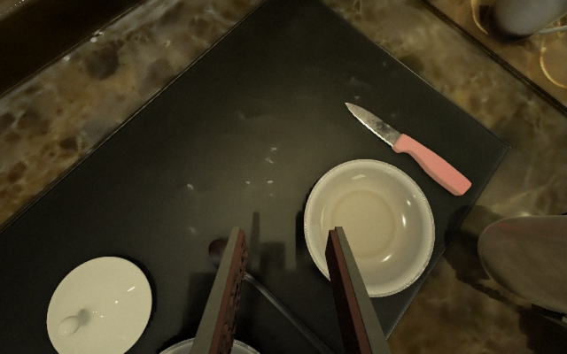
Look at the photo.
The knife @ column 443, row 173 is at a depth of 0.243 m.
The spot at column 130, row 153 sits 0.234 m from the camera.
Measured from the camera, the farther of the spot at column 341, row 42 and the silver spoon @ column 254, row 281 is the spot at column 341, row 42.
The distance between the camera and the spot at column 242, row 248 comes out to 0.089 m.
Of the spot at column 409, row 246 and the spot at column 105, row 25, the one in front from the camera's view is the spot at column 409, row 246.
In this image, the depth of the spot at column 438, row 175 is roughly 0.243 m.
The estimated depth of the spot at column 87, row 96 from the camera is 0.250 m.
